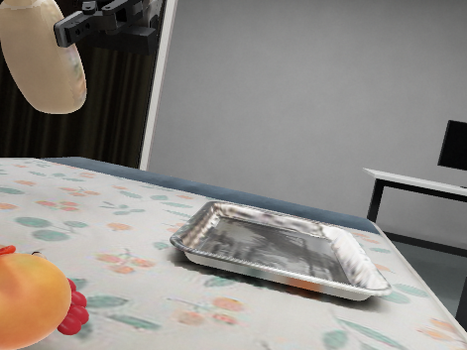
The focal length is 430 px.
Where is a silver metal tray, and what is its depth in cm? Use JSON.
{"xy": [306, 250], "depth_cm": 47.5}
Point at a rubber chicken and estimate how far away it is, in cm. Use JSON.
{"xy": [19, 304], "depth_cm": 15.1}
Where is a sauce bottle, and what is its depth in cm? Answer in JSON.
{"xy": [26, 59], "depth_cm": 41.1}
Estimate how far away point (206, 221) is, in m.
0.49
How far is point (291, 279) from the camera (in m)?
0.34
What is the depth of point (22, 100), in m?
1.01
